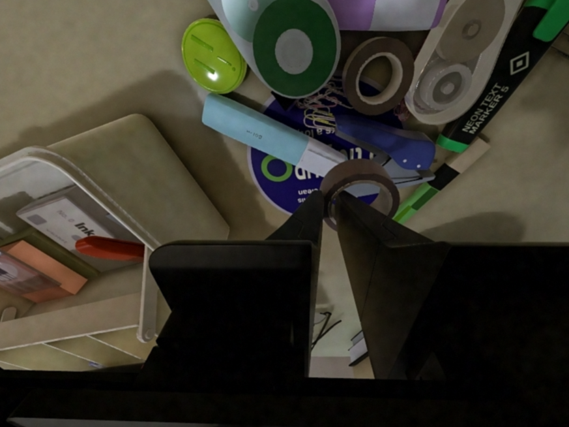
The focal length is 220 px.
Which one is closer up, the spot at [47, 288] or the spot at [146, 151]?
Answer:
the spot at [146, 151]
The blue stapler seen at [394, 153] closer than the spot at [326, 77]?
Answer:
no
The spot at [332, 21] is how far from the clear correction tape seen at [448, 91]?
Answer:
about 8.2 centimetres
Which one is farther, camera-wise: the spot at [43, 362] or the clear correction tape seen at [448, 91]?
Answer:
the spot at [43, 362]
